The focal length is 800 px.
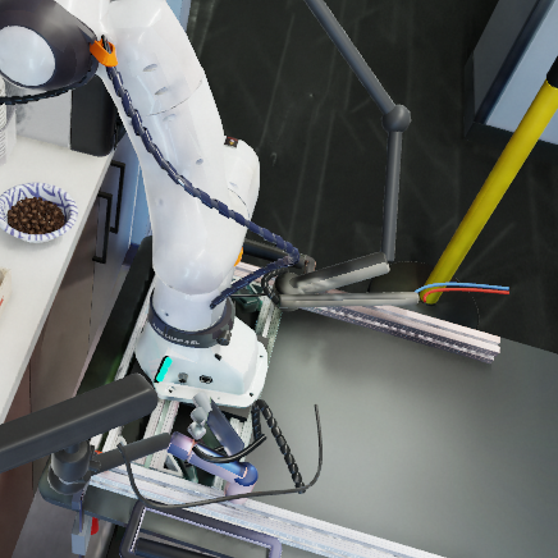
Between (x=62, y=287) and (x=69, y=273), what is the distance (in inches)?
2.09

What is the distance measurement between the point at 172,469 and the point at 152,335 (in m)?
0.21

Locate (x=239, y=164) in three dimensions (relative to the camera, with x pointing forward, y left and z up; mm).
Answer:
(1086, 56, 150)

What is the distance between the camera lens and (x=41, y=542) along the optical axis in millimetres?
1943

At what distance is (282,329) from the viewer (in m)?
1.48

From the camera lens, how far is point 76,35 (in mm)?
828

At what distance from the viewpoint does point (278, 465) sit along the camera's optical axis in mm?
1290

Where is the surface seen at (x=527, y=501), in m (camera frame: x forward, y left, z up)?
(1.361, -0.406, -0.370)

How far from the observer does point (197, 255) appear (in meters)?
0.98

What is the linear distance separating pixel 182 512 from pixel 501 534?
0.52m

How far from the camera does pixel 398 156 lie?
1.43 metres

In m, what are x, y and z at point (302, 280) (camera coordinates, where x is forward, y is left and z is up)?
(1.434, -0.037, -0.006)

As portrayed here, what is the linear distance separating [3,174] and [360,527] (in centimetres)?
95.1

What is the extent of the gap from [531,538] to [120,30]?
39.29 inches

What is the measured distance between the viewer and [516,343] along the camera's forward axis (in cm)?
158.5

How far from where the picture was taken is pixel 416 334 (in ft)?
5.00

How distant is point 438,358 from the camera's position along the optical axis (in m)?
1.52
